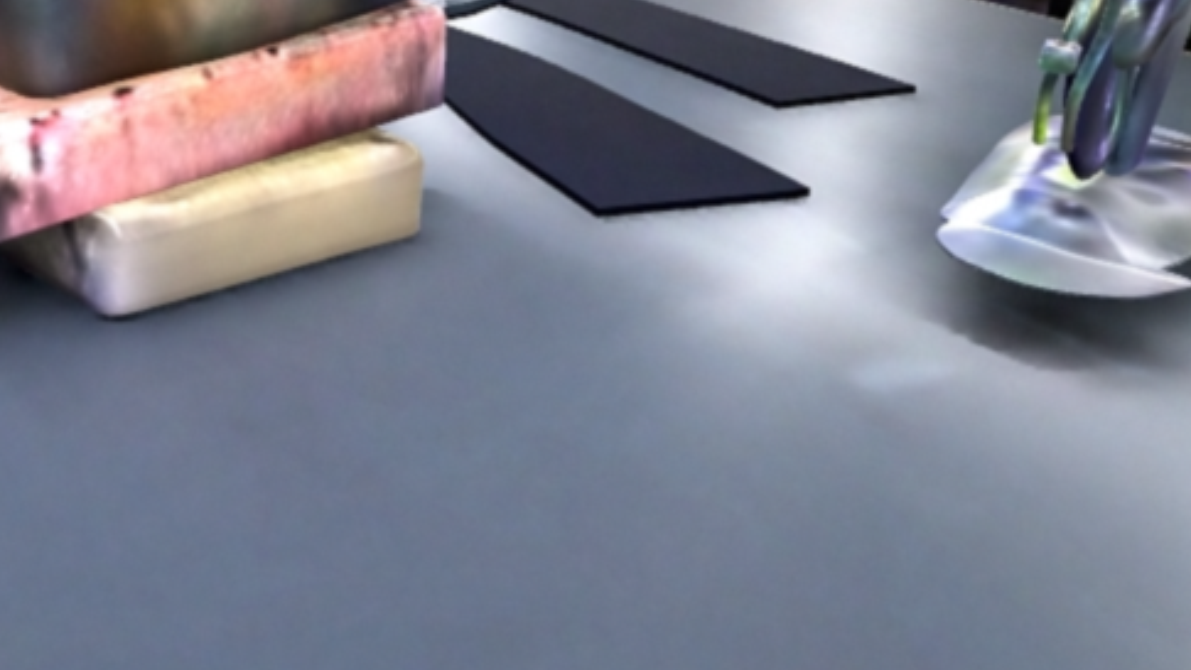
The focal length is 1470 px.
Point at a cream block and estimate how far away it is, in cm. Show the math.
Pixel: (222, 236)
Opposite edges: (49, 283), (422, 173)
Size in pixels = sqrt((422 - 49)^2 + (283 - 173)^2) = 389 px
Physical size: about 9.8 cm
Depth = focal length * physical size / size in pixels = 1470 * 9.8 / 389 = 37.0 cm
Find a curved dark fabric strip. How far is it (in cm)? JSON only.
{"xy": [806, 84], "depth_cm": 59.2}
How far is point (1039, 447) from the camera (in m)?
0.318
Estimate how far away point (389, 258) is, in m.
0.382
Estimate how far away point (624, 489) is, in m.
0.284
